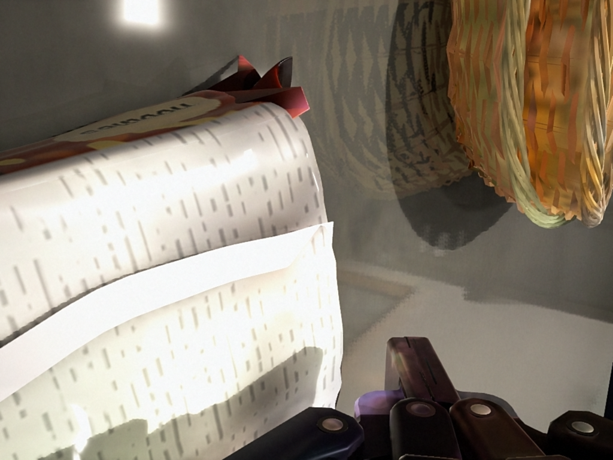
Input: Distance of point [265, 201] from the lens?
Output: 154 millimetres
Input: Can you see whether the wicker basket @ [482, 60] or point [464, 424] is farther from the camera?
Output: the wicker basket @ [482, 60]
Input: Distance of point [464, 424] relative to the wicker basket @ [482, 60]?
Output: 197 millimetres
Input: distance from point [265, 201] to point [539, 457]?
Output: 85 millimetres
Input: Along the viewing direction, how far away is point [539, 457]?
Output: 101 millimetres
